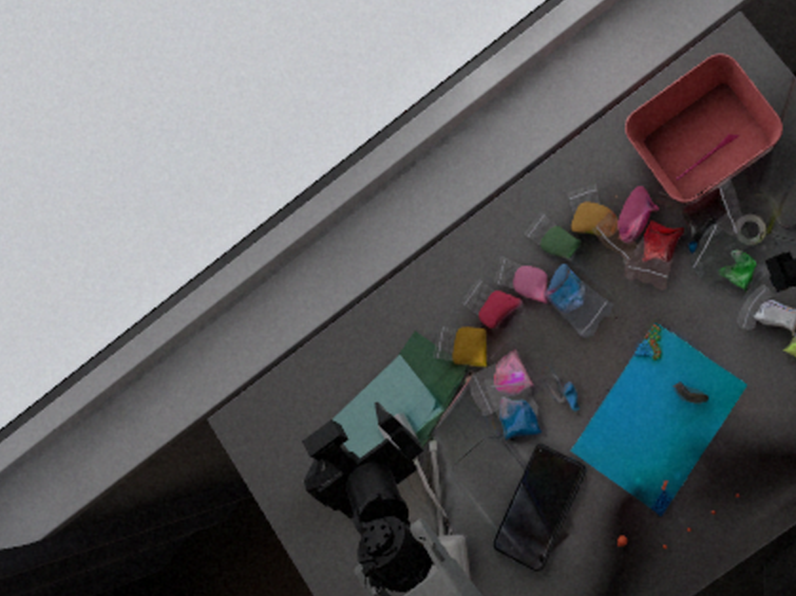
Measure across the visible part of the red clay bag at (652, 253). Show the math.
Actual span ≈ 8.2 cm
Edges: (643, 282), (661, 226)
Span in pixels = √((661 − 643)² + (282 − 226)²) = 59 px
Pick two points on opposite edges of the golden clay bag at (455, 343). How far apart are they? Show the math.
Actual span ≈ 7.7 cm
Edges: (435, 341), (486, 348)
Span in pixels = √((486 − 435)² + (348 − 341)²) = 51 px
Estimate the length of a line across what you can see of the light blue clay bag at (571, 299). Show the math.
Actual span ≈ 8.8 cm
Edges: (550, 281), (599, 322)
Span in pixels = √((599 − 550)² + (322 − 281)²) = 64 px
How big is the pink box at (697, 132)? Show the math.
Actual span ≈ 17.0 cm
Edges: (649, 168), (757, 90)
Span in pixels = √((757 − 649)² + (168 − 90)²) = 133 px
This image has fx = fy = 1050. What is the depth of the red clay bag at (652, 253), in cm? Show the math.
Depth = focal length × actual span / span in pixels = 1050 × 8.2 / 59 = 145.9 cm
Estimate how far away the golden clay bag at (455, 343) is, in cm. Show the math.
Depth = focal length × actual span / span in pixels = 1050 × 7.7 / 51 = 158.5 cm
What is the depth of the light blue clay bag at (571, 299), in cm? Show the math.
Depth = focal length × actual span / span in pixels = 1050 × 8.8 / 64 = 144.4 cm
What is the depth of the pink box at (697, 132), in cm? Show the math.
Depth = focal length × actual span / span in pixels = 1050 × 17.0 / 133 = 134.2 cm
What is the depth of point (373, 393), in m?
1.522
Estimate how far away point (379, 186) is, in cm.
156.9
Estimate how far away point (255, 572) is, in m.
2.324
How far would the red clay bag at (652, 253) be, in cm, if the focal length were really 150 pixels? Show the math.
Depth = focal length × actual span / span in pixels = 150 × 8.2 / 59 = 20.8 cm
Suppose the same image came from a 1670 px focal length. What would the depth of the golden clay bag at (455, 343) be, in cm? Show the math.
Depth = focal length × actual span / span in pixels = 1670 × 7.7 / 51 = 252.1 cm
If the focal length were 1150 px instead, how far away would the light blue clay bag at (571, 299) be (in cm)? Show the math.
Depth = focal length × actual span / span in pixels = 1150 × 8.8 / 64 = 158.1 cm
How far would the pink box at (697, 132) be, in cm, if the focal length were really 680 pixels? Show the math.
Depth = focal length × actual span / span in pixels = 680 × 17.0 / 133 = 86.9 cm
